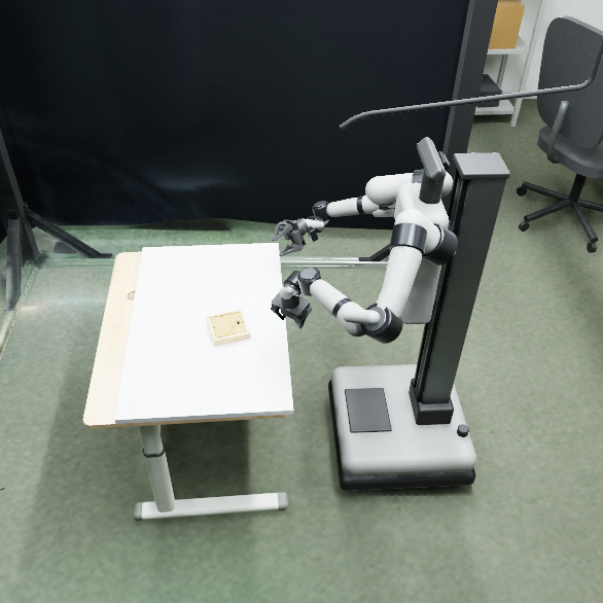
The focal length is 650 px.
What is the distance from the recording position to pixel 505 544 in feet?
7.362

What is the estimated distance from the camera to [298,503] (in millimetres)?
2346

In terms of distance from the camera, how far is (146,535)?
224.8cm

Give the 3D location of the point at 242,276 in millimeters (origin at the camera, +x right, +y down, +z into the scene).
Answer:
(-212, -91, 2348)

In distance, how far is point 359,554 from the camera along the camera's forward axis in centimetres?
221.1

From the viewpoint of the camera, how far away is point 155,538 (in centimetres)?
224.1

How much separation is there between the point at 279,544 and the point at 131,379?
2.545ft

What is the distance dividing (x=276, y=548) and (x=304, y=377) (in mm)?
770

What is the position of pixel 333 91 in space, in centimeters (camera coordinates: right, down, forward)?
(14.3, -92.8, 287.0)

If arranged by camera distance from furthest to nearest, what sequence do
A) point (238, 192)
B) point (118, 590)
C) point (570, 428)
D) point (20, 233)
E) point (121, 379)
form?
point (238, 192) > point (20, 233) > point (570, 428) > point (118, 590) > point (121, 379)

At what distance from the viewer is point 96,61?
9.021 feet

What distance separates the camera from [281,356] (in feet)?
6.765

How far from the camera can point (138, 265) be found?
7.908 feet

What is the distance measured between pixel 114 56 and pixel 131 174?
613 millimetres

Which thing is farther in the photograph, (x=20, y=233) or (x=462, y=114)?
(x=20, y=233)

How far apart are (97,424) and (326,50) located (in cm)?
179.0

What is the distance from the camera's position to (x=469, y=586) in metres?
2.137

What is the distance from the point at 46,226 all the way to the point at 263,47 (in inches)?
52.85

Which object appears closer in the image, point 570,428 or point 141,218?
point 570,428

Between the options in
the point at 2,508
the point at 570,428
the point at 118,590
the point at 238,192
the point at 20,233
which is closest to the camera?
the point at 118,590

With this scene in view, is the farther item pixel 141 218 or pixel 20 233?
pixel 141 218

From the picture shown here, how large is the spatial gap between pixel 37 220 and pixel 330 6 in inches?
65.91

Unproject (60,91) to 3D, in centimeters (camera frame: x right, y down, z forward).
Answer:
(-104.4, -91.1, 282.7)
